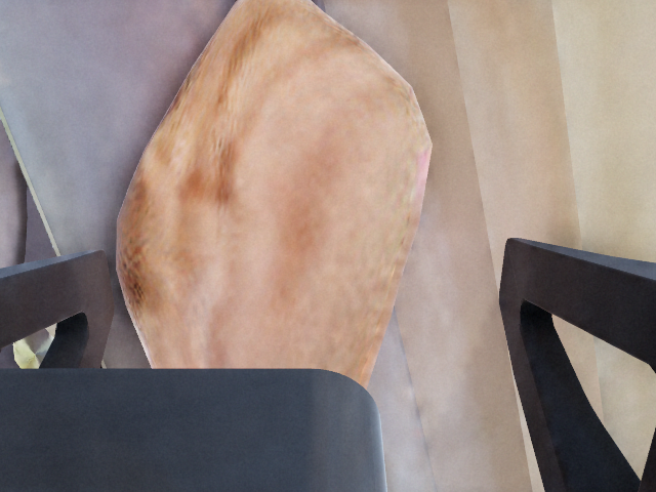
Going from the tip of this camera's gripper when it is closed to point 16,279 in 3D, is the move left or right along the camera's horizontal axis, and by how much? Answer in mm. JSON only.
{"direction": "left", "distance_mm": 40}

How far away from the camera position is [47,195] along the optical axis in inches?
6.10

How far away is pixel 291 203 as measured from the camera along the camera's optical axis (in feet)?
0.395

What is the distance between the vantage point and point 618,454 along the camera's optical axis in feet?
0.351

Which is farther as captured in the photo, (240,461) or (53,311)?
(53,311)

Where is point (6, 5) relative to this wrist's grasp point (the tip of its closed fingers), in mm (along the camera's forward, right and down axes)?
(4, -61, -55)

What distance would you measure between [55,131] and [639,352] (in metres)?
0.124

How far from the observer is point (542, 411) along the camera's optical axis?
113mm

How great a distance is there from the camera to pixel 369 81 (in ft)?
0.400

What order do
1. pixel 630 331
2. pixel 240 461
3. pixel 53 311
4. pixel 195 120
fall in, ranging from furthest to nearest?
1. pixel 195 120
2. pixel 53 311
3. pixel 630 331
4. pixel 240 461

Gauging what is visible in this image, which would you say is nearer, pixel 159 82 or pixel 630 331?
pixel 630 331

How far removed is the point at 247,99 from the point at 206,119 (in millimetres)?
11

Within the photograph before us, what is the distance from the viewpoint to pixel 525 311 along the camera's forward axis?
12.3 centimetres

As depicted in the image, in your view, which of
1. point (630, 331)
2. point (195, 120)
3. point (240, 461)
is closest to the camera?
point (240, 461)

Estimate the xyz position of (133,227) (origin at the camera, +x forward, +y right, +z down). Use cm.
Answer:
(14.0, -3.9, -0.4)

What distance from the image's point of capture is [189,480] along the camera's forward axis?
4.7 cm

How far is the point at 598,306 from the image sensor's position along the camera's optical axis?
91 mm

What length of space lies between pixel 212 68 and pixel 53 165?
0.047 metres

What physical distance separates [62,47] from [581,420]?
0.407ft

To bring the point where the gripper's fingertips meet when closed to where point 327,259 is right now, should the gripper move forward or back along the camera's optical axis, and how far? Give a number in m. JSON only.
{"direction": "back", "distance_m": 0.018}

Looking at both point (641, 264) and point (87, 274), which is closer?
point (641, 264)

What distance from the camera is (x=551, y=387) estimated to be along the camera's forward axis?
0.115 m

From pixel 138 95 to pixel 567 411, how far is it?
107 millimetres

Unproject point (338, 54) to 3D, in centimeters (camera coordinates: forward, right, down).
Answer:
(12.3, 0.2, -3.4)

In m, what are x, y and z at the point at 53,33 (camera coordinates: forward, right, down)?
(0.145, -0.057, -0.044)

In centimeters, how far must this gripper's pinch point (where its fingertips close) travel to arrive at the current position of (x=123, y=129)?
5.3

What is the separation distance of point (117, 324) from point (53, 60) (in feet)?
0.202
